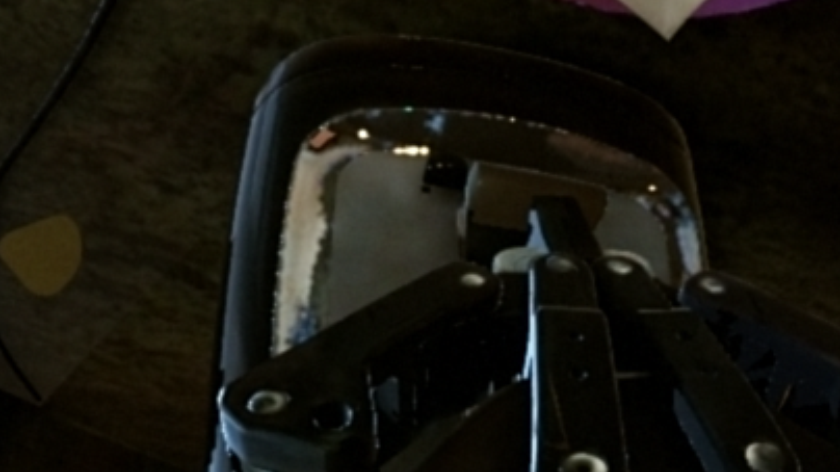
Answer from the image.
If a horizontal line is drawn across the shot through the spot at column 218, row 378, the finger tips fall above it.
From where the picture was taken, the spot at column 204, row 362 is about 40.3 cm away.
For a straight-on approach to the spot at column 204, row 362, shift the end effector 18.0 cm to the left and 17.5 cm down.
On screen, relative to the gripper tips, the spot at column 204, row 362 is lower.
